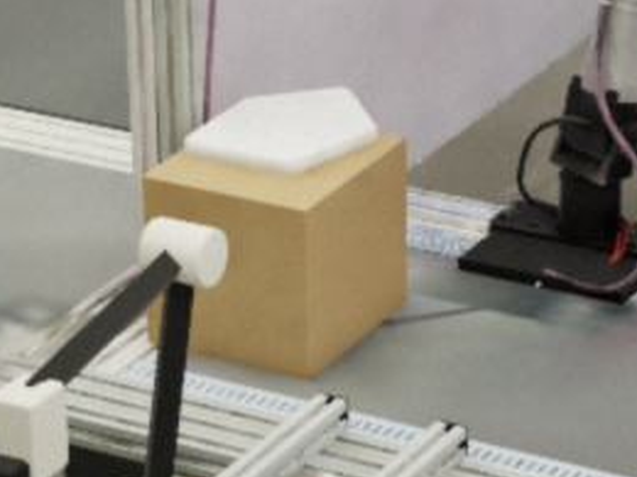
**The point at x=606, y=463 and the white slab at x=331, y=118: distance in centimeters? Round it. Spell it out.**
Forty-seven centimetres

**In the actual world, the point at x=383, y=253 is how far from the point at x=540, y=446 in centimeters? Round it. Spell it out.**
Thirty-one centimetres

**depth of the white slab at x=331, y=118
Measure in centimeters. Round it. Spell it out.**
Three hundred sixty centimetres

